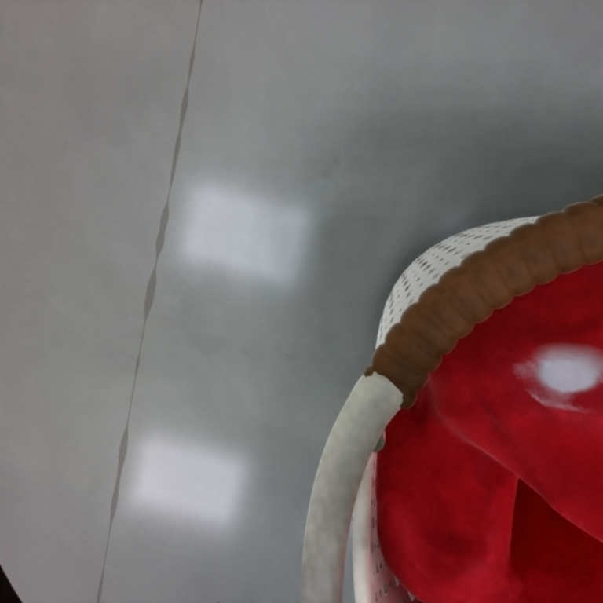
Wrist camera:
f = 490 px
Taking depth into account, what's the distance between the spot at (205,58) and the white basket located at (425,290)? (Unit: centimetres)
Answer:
18.7 centimetres
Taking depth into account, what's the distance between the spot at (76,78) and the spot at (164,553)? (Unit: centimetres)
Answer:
28.0 centimetres
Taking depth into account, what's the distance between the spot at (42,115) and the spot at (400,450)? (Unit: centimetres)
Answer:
23.9 centimetres
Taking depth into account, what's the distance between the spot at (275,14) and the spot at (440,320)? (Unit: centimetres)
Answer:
19.4 centimetres
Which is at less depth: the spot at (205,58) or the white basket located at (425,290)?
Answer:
The white basket located at (425,290) is closer.
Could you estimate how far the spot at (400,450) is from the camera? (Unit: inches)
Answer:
I'd estimate 8.3 inches.
